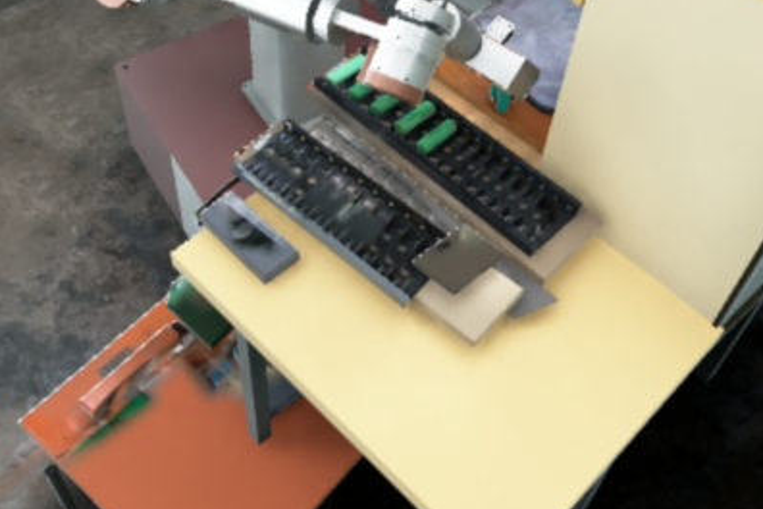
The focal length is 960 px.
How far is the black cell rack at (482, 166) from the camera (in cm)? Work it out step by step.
Real size ≈ 11.6 cm
Edge pixels: (425, 192), (478, 127)
Apparent size = √((478 − 425)² + (192 − 127)²) = 84 px
Distance from the camera = focal length × real size ÷ apparent size = 960 × 11.6 ÷ 84 = 132.6 cm
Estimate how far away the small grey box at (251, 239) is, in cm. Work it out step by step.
Real size ≈ 13.3 cm
Edge pixels: (213, 202), (285, 271)
Apparent size = √((285 − 213)² + (271 − 202)²) = 100 px
Distance from the camera = focal length × real size ÷ apparent size = 960 × 13.3 ÷ 100 = 127.7 cm
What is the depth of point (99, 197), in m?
2.186
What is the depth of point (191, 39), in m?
2.098
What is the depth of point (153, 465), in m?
1.520
